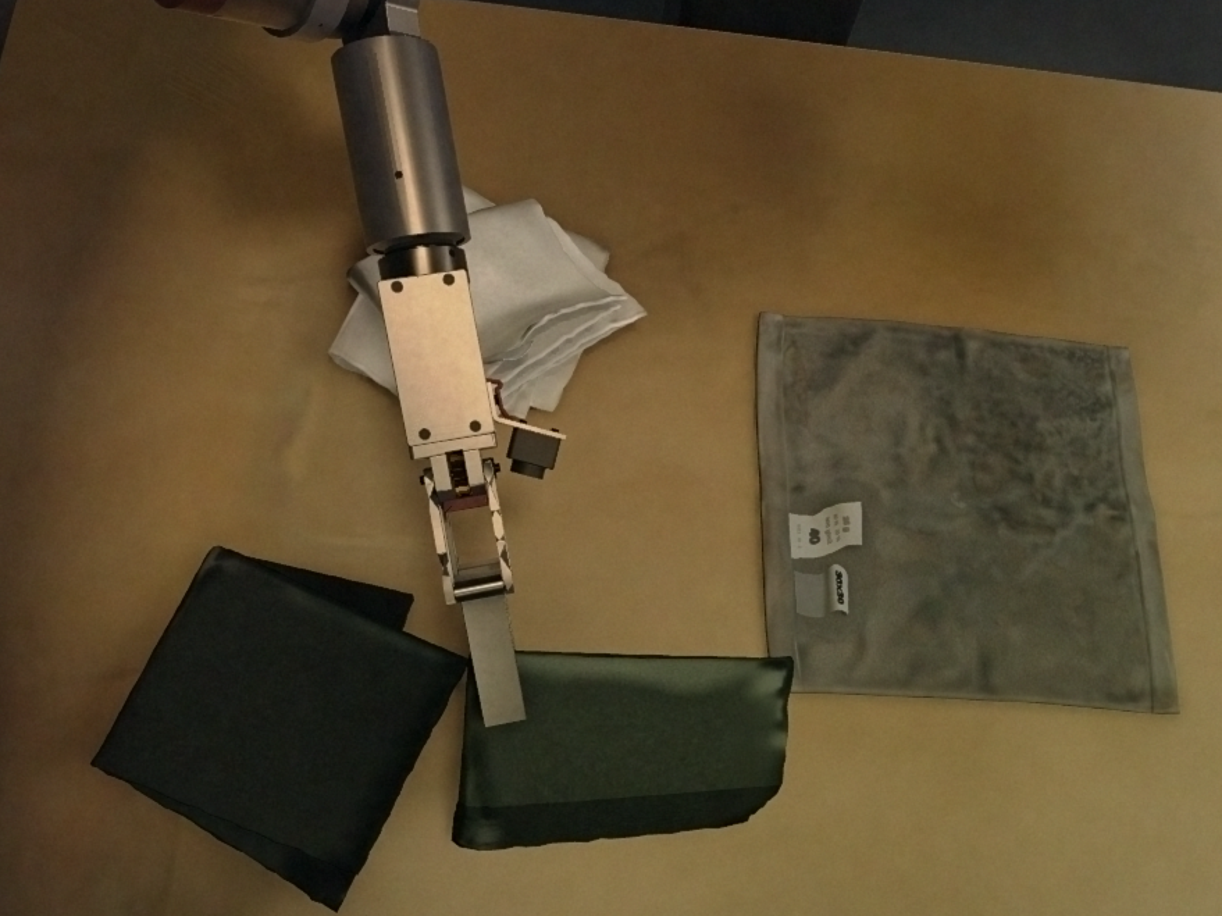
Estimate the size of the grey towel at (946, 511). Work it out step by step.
Actual size: about 30.7 cm
Endpoints: (760, 501), (1156, 524)
Apparent size = sqrt((1156 - 760)^2 + (524 - 501)^2) = 397 px
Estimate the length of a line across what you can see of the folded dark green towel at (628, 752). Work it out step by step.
Actual size: about 16.9 cm
Endpoints: (461, 749), (786, 756)
Apparent size = sqrt((786 - 461)^2 + (756 - 749)^2) = 325 px
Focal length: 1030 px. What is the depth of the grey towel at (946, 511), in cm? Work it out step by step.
Distance from the camera = focal length * actual size / apparent size = 1030 * 30.7 / 397 = 79.6 cm
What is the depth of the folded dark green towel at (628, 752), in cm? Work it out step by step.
Distance from the camera = focal length * actual size / apparent size = 1030 * 16.9 / 325 = 53.6 cm
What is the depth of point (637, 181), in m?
0.830
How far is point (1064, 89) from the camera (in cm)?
91.6
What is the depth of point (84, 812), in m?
0.637
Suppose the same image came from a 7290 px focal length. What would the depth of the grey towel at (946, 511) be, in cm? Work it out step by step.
Distance from the camera = focal length * actual size / apparent size = 7290 * 30.7 / 397 = 563.7 cm
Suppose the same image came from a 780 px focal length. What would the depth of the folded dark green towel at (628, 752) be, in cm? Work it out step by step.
Distance from the camera = focal length * actual size / apparent size = 780 * 16.9 / 325 = 40.6 cm
